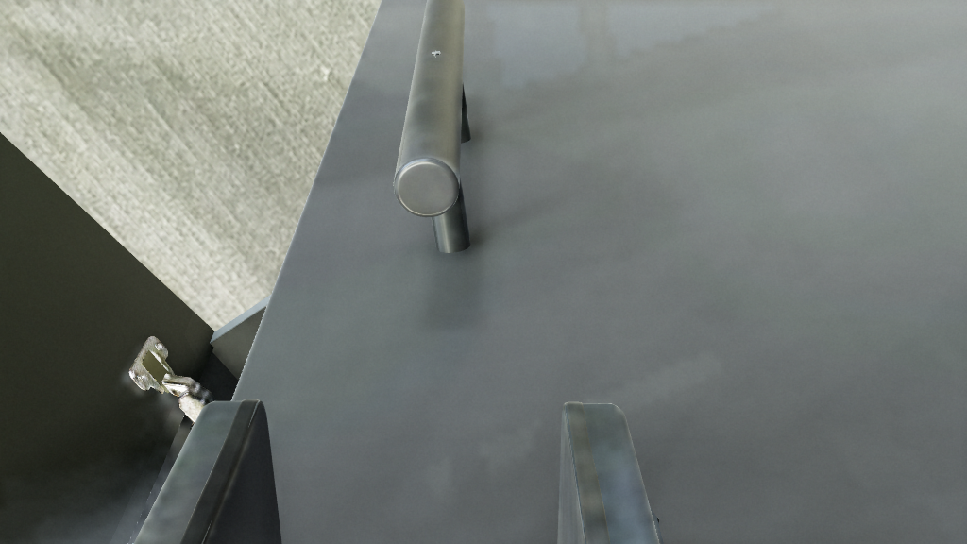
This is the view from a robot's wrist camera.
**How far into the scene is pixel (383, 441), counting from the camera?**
Approximately 184 mm.

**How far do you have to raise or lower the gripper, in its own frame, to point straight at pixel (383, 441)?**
22 mm down.

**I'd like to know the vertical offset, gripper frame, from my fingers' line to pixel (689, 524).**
21 mm down.

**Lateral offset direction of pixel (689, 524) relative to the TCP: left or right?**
Right.

